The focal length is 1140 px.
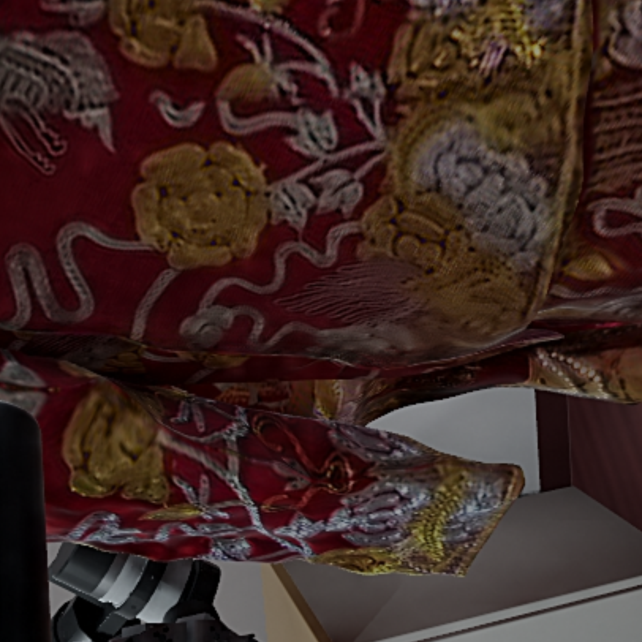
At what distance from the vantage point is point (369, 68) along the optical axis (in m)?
0.401

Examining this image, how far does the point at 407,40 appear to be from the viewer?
0.400 m

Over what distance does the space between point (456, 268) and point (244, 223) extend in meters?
0.083

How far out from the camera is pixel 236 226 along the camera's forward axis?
41.4 centimetres

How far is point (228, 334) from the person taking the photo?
44.2 centimetres

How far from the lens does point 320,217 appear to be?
417mm

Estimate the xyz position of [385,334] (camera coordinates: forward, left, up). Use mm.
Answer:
(454, -26, -5)

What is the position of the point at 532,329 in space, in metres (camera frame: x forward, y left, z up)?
(0.496, -0.092, -0.004)

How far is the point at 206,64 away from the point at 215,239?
64mm

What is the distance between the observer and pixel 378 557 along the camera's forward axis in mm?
481

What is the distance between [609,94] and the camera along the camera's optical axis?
42.9 cm

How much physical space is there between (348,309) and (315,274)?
0.073ft

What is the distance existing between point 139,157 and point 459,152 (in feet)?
0.379

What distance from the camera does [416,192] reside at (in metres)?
0.418

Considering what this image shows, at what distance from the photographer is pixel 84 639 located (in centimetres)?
105.1

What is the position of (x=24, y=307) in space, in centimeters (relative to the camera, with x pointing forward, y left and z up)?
(40.8, 10.4, 0.5)

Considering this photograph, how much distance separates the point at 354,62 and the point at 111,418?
153mm
